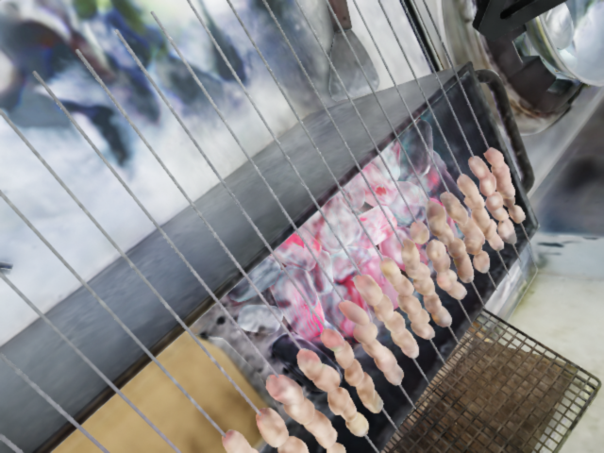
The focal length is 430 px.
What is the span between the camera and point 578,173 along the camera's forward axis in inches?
36.59

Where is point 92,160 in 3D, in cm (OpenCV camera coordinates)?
(-21.7, -6.8, 45.1)

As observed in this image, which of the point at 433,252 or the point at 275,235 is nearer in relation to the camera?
the point at 275,235

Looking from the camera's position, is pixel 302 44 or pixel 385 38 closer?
pixel 302 44

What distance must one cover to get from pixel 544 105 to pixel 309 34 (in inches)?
21.52

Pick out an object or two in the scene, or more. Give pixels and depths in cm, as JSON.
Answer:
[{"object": "wire grill basket", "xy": [479, 376], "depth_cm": 62.6}, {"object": "meat skewer", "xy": [473, 191], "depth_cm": 37.6}]

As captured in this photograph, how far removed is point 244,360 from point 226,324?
0.112 ft

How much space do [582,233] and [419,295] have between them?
19.72 inches

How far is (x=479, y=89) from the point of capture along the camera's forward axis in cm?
39.2

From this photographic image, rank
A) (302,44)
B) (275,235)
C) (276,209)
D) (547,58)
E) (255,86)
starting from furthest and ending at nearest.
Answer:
(547,58)
(302,44)
(255,86)
(276,209)
(275,235)

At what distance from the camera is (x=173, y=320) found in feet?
0.84

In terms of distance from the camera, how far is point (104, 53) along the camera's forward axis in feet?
1.50

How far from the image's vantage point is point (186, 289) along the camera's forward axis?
0.29m

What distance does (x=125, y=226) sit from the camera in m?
0.47

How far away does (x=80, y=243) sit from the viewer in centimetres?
44.6

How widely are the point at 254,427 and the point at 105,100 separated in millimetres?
357

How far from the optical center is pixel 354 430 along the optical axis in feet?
1.02

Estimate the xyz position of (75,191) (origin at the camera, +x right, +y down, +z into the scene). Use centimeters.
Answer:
(-23.0, -3.6, 44.3)
